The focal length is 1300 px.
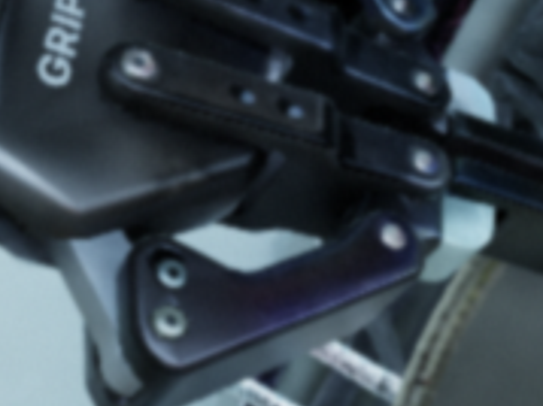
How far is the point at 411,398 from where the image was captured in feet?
0.971

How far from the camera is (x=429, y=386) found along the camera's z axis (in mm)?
295

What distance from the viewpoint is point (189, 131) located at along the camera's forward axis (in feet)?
0.746

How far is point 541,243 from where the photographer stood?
0.858 ft

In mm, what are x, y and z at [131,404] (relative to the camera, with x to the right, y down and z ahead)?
(-22, 33, 213)

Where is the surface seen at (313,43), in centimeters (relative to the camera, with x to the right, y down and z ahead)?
(0.8, -2.9, 24.1)

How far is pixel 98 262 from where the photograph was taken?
0.706 ft

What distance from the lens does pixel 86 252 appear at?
21.5 cm

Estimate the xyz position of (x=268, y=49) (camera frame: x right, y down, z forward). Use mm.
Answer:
(0, -29, 244)

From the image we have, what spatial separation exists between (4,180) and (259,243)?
0.469 m

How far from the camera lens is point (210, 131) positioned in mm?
227

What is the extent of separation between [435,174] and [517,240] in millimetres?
31

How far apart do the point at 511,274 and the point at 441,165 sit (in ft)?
0.168

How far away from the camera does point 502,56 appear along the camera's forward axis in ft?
1.836

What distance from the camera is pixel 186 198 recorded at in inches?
8.83
